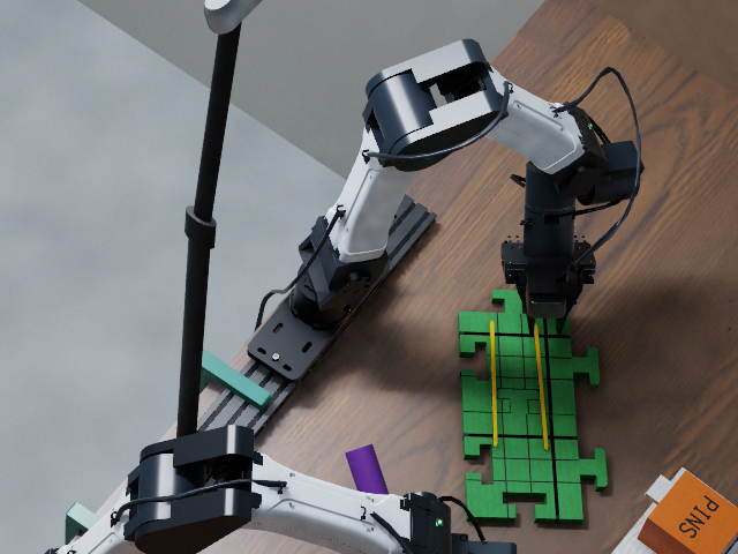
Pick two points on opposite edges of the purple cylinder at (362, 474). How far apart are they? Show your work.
Actual span ≈ 3.1 cm
Edge pixels: (352, 478), (380, 469)
Span in the image = √((380 - 352)² + (478 - 469)²) = 29 px
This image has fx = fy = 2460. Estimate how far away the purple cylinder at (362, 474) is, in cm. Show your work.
Depth = focal length · actual span / span in the image = 2460 · 3.1 / 29 = 263.0 cm
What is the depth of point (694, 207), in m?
2.984
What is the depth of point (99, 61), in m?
3.887
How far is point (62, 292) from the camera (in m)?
3.672
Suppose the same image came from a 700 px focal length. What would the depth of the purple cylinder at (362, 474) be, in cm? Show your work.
Depth = focal length · actual span / span in the image = 700 · 3.1 / 29 = 74.8 cm
